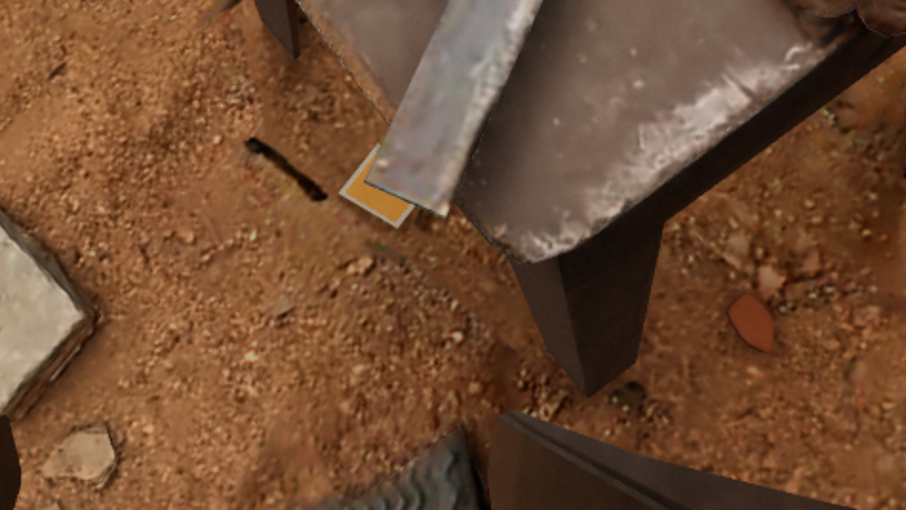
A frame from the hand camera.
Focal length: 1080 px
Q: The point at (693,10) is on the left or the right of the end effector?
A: right
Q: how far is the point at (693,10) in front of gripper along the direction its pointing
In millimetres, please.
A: 149 mm
